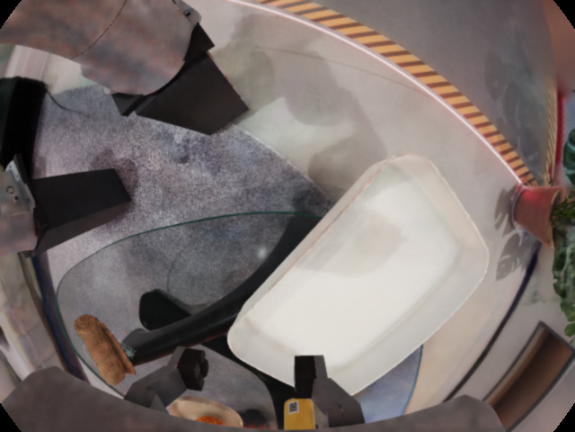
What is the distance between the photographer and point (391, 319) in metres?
0.361

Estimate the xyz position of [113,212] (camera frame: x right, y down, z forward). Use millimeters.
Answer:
(-583, -11, 644)

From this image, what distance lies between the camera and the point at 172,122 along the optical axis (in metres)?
0.403

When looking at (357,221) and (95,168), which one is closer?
(357,221)

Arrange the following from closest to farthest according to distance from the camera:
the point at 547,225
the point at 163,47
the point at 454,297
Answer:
the point at 163,47, the point at 454,297, the point at 547,225

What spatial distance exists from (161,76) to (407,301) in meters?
0.512

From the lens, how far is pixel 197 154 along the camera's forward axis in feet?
2.182

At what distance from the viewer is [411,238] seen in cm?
32.6

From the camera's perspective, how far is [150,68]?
221 millimetres

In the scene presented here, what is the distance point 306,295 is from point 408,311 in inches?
7.43

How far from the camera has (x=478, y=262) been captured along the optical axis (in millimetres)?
280

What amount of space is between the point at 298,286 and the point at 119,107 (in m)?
0.387

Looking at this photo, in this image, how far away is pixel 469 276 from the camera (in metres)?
0.290

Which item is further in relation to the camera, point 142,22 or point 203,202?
point 203,202

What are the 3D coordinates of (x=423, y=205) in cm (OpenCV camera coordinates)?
(20.4, -1.6, 31.4)

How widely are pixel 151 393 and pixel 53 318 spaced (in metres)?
1.708

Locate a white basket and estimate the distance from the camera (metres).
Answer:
[373, 270], 0.337 metres

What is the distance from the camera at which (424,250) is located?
331mm
